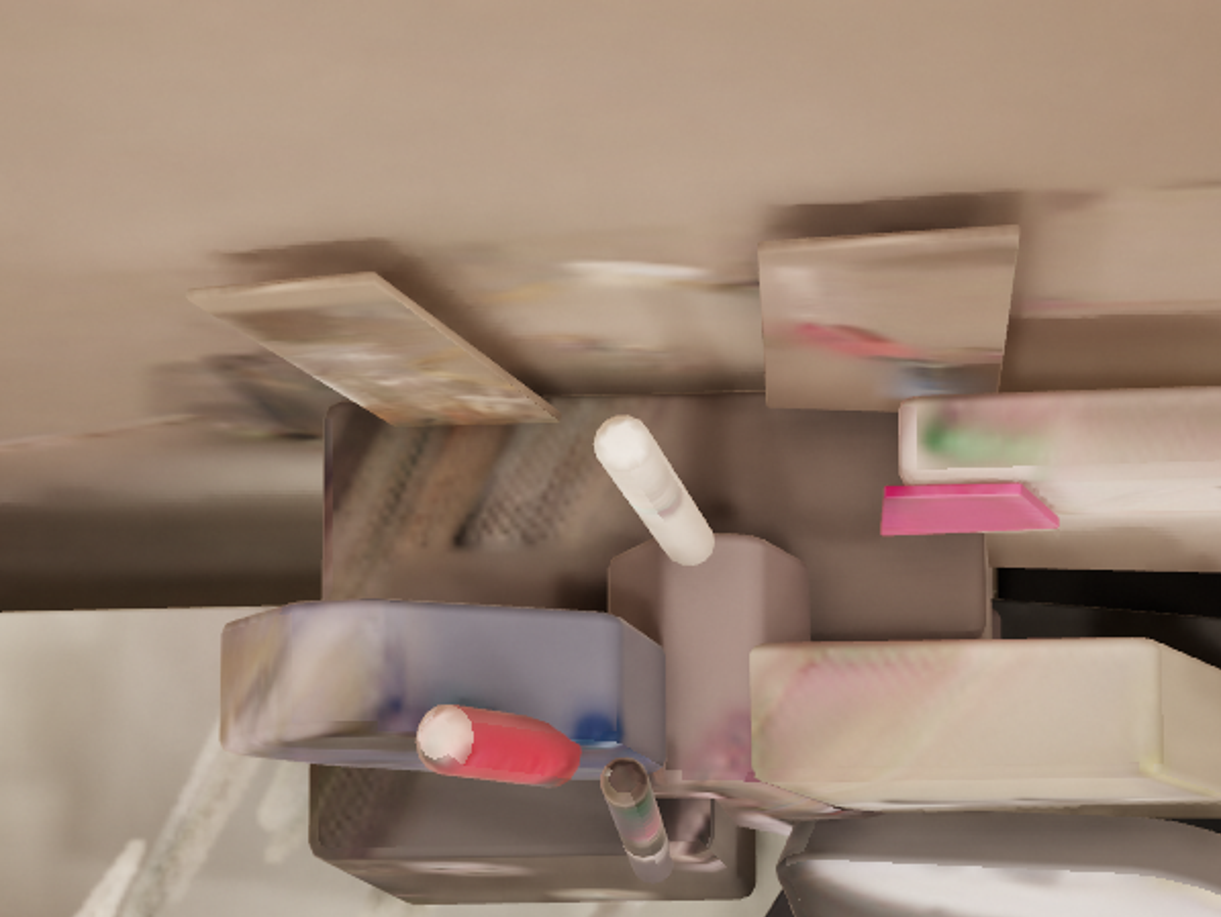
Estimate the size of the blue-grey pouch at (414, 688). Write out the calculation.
Real size ≈ 6.9 cm
Edge pixels: (220, 676), (665, 704)
Size in pixels = √((665 − 220)² + (704 − 676)²) = 446 px
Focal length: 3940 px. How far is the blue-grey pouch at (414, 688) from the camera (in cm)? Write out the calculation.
Depth = focal length × real size ÷ size in pixels = 3940 × 6.9 ÷ 446 = 61.0 cm
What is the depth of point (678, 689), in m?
0.614
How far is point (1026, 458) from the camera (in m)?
0.602
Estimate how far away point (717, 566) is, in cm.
61.9
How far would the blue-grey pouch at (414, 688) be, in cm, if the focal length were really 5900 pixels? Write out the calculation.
Depth = focal length × real size ÷ size in pixels = 5900 × 6.9 ÷ 446 = 91.3 cm
